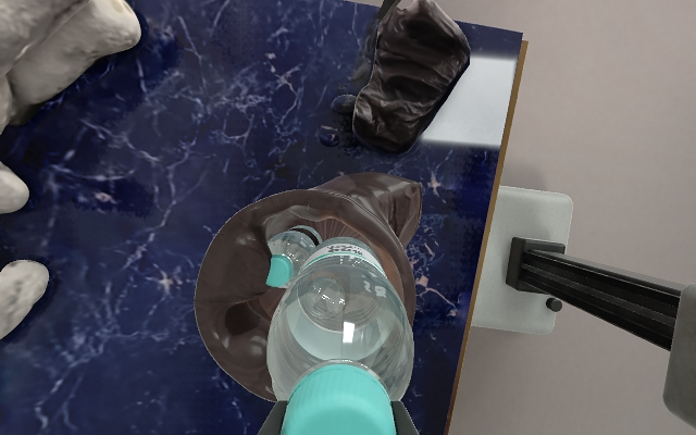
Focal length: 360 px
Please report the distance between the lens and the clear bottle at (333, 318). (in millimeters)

126 mm

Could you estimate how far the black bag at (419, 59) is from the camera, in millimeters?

543 mm

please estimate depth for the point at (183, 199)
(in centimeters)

57.5 cm

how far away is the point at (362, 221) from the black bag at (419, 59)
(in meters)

0.339 m

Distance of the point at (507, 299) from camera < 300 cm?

Yes

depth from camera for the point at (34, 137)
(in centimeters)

57.2 cm

